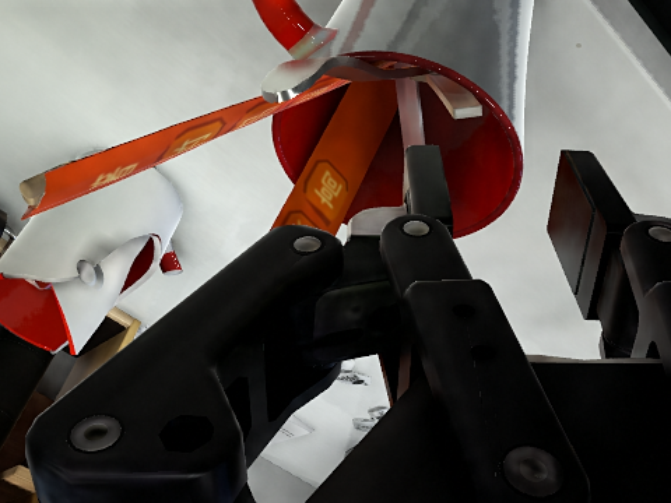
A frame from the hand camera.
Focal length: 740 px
Depth-wise, how much farther is the orange-red paper packet seen at x=80, y=176 than the surface at x=404, y=461? Use inches.
roughly 3.9 inches
Depth-wise, how much farther is the silver utensil seen at x=280, y=80 than the surface at x=292, y=404? Use inches.
roughly 3.2 inches
Depth-wise, how much farther is the surface at x=91, y=127 than the surface at x=621, y=48? Use inches.
roughly 5.5 inches
Depth-wise, how much farther is the surface at x=495, y=81 than the surface at x=559, y=482? Use inches.
roughly 6.5 inches
In this photo, does the surface at x=9, y=158 lie less than 10 inches from the point the shot was taken from? (Y/N)
N
